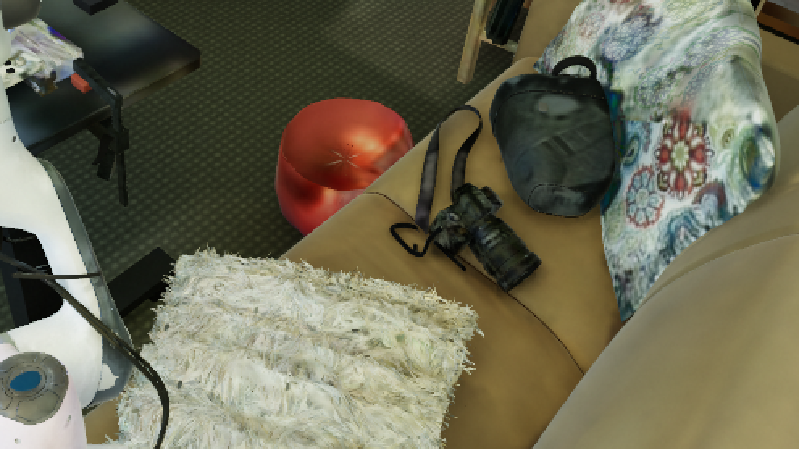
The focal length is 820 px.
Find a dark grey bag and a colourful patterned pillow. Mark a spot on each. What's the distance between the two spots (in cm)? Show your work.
Dark grey bag: at (570, 154), depth ≈ 145.1 cm
Colourful patterned pillow: at (681, 178), depth ≈ 129.2 cm
Gap in the image plane ≈ 12.4 cm
Depth gap = 145.1 - 129.2 = 15.9 cm
Total distance = √(gap in the image plane² + depth gap²) = √(12.4² + 15.9²) = 20.2 cm
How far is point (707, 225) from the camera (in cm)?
123.4
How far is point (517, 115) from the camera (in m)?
1.493
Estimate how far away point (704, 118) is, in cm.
124.1
